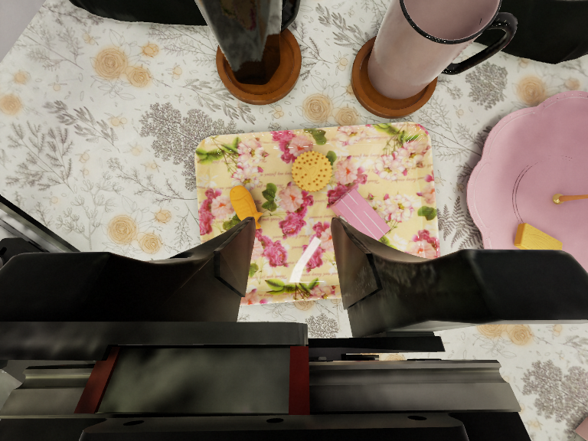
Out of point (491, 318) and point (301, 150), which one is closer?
point (491, 318)

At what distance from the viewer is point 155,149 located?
0.259 meters

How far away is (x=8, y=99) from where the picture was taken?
0.847 feet

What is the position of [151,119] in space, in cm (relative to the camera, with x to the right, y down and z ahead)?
(-18.9, -13.4, 26.0)

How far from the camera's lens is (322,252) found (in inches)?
10.16

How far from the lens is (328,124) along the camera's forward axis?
26.2cm

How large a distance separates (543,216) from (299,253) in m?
0.324

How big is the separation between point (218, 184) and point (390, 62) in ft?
0.790

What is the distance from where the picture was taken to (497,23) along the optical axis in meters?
0.177

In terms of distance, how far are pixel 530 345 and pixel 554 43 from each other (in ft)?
1.276

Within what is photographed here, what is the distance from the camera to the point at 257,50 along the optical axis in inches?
7.83

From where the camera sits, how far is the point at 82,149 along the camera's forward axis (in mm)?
258

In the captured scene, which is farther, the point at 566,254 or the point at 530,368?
the point at 530,368

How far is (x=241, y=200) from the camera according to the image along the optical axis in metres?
0.241

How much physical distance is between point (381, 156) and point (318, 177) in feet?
0.300

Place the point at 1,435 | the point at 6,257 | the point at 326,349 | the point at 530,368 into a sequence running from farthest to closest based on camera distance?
the point at 530,368 > the point at 6,257 > the point at 326,349 > the point at 1,435

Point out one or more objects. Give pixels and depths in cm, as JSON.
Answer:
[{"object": "mauve mug", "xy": [405, 64], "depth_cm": 20.1}, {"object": "brown coaster", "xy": [264, 96], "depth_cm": 25.2}, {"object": "round biscuit", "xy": [304, 171], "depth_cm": 24.8}, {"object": "orange toy pastry", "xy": [242, 202], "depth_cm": 24.1}]

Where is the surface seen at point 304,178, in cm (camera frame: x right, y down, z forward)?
(1.3, -5.4, 24.8)
